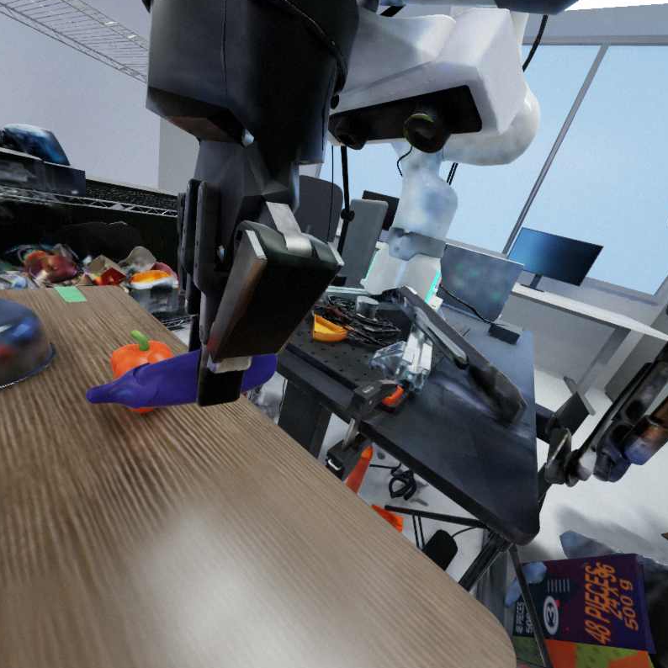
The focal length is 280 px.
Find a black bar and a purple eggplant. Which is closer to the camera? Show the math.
Black bar: at (495, 393), depth ≈ 38.3 cm
Purple eggplant: at (151, 385), depth ≈ 13.2 cm
Comparison: 13.2 < 38.3
Closer: purple eggplant
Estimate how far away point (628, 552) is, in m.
1.08
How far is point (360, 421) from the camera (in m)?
0.31
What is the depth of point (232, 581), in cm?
16.1
